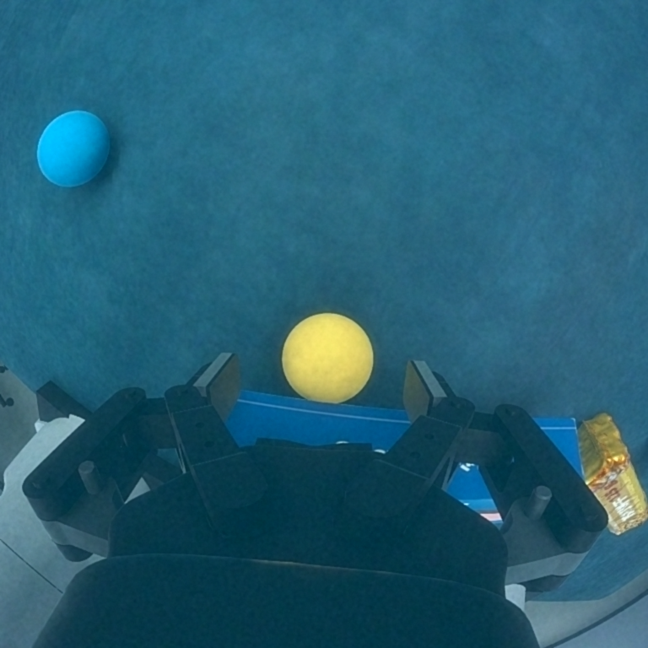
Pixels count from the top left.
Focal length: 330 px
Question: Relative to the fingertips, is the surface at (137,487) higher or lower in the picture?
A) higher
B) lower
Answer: B

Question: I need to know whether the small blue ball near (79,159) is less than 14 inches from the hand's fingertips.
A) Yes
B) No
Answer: A

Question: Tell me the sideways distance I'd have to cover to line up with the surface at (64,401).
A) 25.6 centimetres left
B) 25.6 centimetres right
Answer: A

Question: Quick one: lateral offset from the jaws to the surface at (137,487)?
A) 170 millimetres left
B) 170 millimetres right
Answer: A

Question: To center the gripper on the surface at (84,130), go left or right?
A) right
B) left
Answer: B

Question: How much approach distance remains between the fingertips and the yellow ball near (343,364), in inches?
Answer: 0.3 inches

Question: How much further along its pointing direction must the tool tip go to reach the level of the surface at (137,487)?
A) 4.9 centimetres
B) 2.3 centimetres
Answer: A

